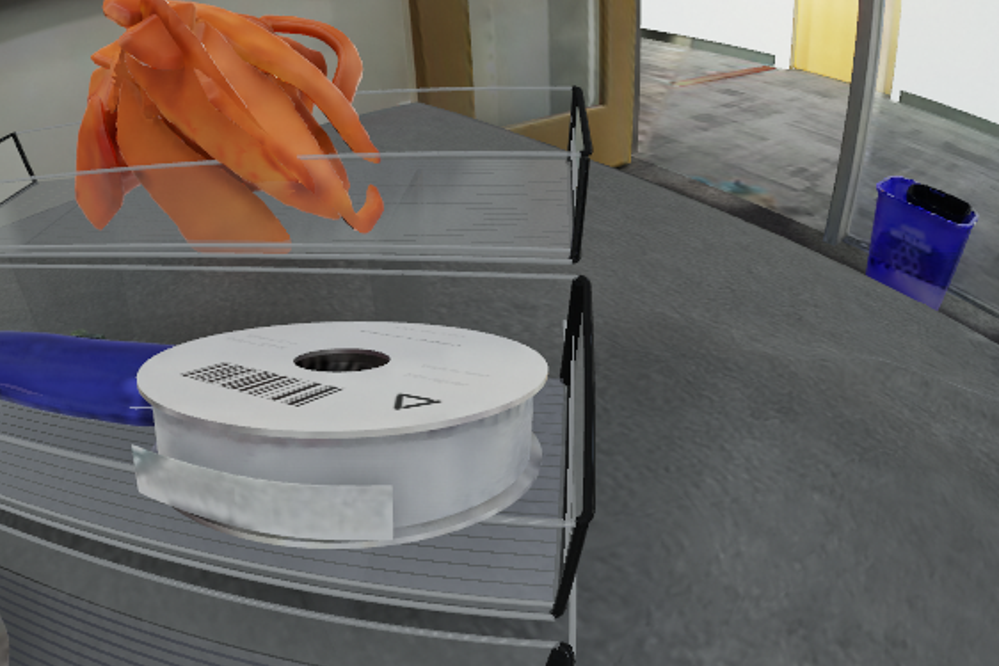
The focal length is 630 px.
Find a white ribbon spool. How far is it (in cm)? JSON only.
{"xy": [292, 409], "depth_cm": 9.5}
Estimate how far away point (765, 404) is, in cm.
20.4
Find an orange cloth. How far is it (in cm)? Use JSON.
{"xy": [183, 87], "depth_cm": 14.4}
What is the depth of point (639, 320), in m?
0.26
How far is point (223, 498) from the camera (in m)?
0.09
